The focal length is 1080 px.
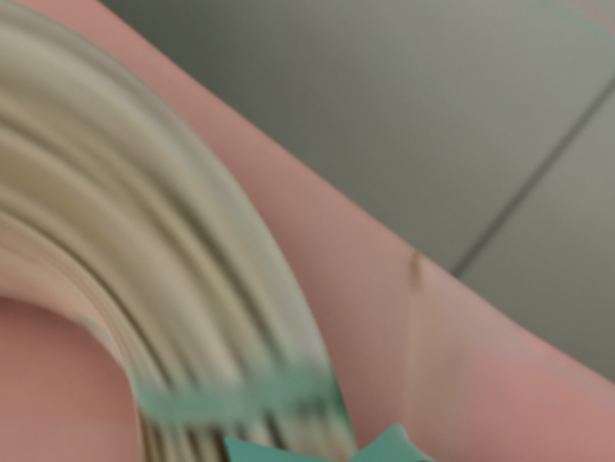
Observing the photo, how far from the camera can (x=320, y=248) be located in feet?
0.782

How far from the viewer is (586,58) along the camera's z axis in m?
0.596

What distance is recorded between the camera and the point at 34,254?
0.186 meters

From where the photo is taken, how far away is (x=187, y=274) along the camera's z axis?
167mm

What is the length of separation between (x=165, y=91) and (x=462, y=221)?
33.6cm

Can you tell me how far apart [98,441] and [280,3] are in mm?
407

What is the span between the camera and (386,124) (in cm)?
57.6

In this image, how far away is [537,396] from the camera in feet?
0.763

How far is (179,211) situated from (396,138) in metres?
0.411

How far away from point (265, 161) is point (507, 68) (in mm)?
373

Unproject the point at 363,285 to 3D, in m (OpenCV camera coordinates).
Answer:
(0.012, 0.012, 0.237)

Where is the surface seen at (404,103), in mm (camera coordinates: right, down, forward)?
(51, -68, 580)

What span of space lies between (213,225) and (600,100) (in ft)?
1.499

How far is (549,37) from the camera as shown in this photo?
59.8 centimetres

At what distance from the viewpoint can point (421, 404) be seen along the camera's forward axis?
230 mm

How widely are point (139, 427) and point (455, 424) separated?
7.8cm

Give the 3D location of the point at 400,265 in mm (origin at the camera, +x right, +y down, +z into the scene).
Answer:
(20, 8, 239)

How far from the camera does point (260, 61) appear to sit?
1.906ft
